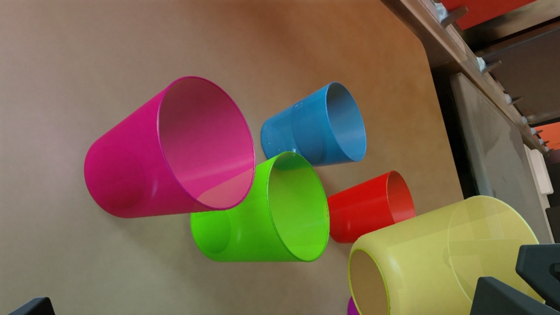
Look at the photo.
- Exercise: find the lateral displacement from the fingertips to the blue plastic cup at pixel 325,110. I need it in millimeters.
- right 55 mm
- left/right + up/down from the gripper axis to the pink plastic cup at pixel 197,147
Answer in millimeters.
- left 43 mm; down 50 mm
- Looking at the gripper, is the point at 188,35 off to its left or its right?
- left
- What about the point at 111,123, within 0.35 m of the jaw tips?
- yes
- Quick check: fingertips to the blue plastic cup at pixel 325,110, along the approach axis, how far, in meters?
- 0.280 m
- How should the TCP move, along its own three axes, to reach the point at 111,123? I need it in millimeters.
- left 101 mm; down 36 mm; forward 205 mm
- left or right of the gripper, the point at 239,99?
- left
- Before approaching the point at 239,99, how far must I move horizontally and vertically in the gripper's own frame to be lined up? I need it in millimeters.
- left 21 mm; down 66 mm
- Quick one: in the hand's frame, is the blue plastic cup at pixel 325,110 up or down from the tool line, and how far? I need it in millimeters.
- down 58 mm
